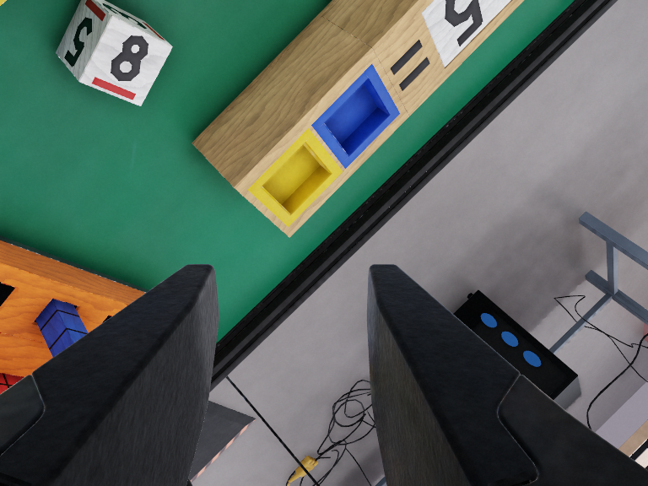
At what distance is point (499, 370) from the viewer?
0.06 metres

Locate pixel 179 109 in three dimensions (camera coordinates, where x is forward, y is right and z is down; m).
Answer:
(0.326, -0.075, -0.069)

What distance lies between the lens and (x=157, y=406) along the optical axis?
0.07 metres

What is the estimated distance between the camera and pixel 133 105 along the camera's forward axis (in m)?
0.31

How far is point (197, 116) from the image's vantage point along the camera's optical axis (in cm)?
33.5

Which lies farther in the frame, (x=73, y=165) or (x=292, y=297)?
(x=292, y=297)

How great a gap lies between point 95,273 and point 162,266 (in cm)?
4.4

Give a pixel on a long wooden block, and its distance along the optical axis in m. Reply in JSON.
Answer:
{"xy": [335, 57], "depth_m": 0.321}

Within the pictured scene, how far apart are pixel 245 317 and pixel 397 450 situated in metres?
0.40

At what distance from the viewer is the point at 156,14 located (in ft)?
0.95

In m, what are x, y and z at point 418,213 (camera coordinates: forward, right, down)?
(2.070, 0.312, -0.096)

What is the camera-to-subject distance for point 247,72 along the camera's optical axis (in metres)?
0.34

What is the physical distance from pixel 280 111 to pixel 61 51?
0.346 ft

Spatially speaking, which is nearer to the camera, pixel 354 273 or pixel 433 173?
pixel 433 173

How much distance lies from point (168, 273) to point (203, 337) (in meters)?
0.32

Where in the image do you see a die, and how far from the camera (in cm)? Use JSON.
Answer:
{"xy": [89, 45], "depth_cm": 25.4}

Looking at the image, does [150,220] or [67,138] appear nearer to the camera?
[67,138]

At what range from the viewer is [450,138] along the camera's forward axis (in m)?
0.46

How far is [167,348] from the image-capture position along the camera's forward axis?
0.07m
